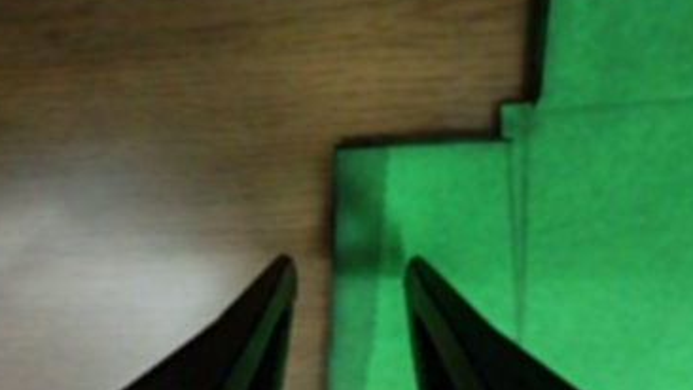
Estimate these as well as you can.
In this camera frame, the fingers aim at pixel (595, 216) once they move up.
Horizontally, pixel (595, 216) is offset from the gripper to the right.
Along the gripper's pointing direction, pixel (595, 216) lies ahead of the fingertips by 0.8 centimetres.
